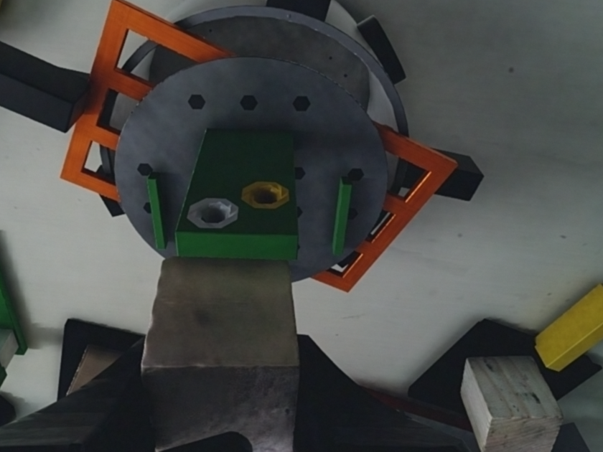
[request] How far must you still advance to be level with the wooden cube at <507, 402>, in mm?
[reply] 167
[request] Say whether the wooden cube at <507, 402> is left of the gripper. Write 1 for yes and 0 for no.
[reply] 0
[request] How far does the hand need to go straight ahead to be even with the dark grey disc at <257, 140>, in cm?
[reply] 4.1
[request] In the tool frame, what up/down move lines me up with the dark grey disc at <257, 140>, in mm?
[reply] 67 up
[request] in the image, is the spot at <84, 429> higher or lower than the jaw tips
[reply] lower
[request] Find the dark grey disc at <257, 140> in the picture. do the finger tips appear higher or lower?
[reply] lower
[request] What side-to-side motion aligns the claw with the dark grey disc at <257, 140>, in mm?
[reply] 10 to the right
